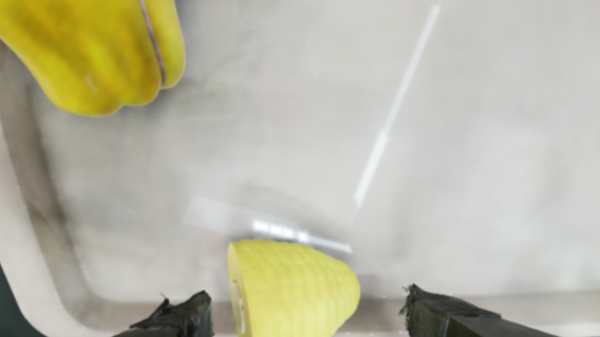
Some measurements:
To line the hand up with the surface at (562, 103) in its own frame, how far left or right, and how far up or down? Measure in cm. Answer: Right by 7.2 centimeters, then up by 5.1 centimeters.
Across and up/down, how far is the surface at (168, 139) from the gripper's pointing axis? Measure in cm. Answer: Left by 3.9 centimeters, then up by 4.1 centimeters.
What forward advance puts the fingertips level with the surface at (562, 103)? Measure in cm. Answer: About 2.0 centimeters.
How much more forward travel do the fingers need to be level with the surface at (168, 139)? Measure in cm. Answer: About 1.8 centimeters.
